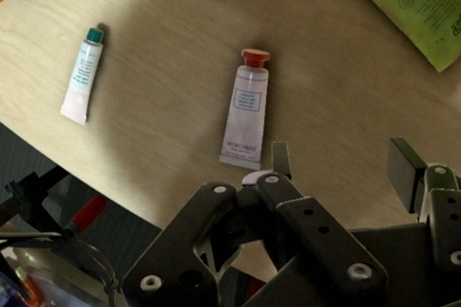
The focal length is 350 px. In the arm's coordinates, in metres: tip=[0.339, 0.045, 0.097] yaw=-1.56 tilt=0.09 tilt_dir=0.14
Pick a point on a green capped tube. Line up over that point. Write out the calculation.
Green capped tube: pixel (81, 81)
Spot straight below the gripper: (320, 122)
Error right in the image: about -0.168 m
Error up in the image: about 0.038 m
Image right, in the arm's axes = (cos(yaw), sin(yaw)) = (cos(-1.56), sin(-1.56)) = (0.011, -1.000)
Image up, in the arm's axes = (-sin(yaw), cos(yaw)) = (1.000, 0.011)
Move = error right * image right + error up * image up = -0.168 * (0.011, -1.000) + 0.038 * (1.000, 0.011) = (0.036, 0.168) m
Goal = tip + move = (0.339, 0.045) + (0.036, 0.168) = (0.375, 0.213) m
Length of the move = sqrt(0.036^2 + 0.168^2) = 0.172 m
Lined up already (within 0.02 m)? 0.172 >= 0.02, so no
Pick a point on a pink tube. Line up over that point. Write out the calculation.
Pink tube: pixel (246, 92)
Spot straight below the gripper: (320, 122)
Error right in the image: about -0.049 m
Error up in the image: about 0.025 m
Image right, in the arm's axes = (cos(yaw), sin(yaw)) = (cos(-1.56), sin(-1.56)) = (0.011, -1.000)
Image up, in the arm's axes = (-sin(yaw), cos(yaw)) = (1.000, 0.011)
Move = error right * image right + error up * image up = -0.049 * (0.011, -1.000) + 0.025 * (1.000, 0.011) = (0.024, 0.049) m
Goal = tip + move = (0.339, 0.045) + (0.024, 0.049) = (0.363, 0.094) m
Length of the move = sqrt(0.024^2 + 0.049^2) = 0.055 m
Lined up already (within 0.02 m)? 0.055 >= 0.02, so no
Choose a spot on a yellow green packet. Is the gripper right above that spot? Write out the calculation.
Yellow green packet: pixel (446, 27)
Spot straight below the gripper: (320, 122)
Error right in the image: about 0.083 m
Error up in the image: about 0.067 m
Image right, in the arm's axes = (cos(yaw), sin(yaw)) = (cos(-1.56), sin(-1.56)) = (0.011, -1.000)
Image up, in the arm's axes = (-sin(yaw), cos(yaw)) = (1.000, 0.011)
Move = error right * image right + error up * image up = 0.083 * (0.011, -1.000) + 0.067 * (1.000, 0.011) = (0.068, -0.082) m
Goal = tip + move = (0.339, 0.045) + (0.068, -0.082) = (0.407, -0.037) m
Length of the move = sqrt(0.068^2 + (-0.082)^2) = 0.107 m
Lined up (within 0.02 m)? 0.107 >= 0.02, so no
